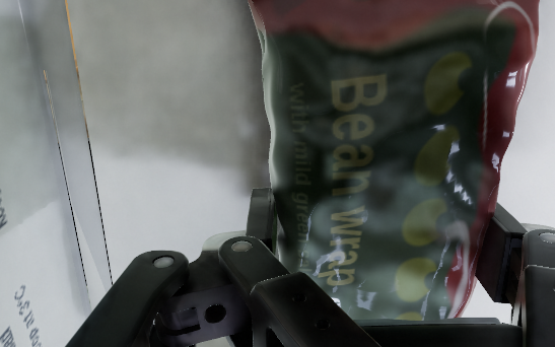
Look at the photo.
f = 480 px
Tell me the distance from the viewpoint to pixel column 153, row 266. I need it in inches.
about 4.4 in
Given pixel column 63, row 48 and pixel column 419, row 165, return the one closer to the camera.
pixel column 419, row 165
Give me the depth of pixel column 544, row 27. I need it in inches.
about 6.0 in
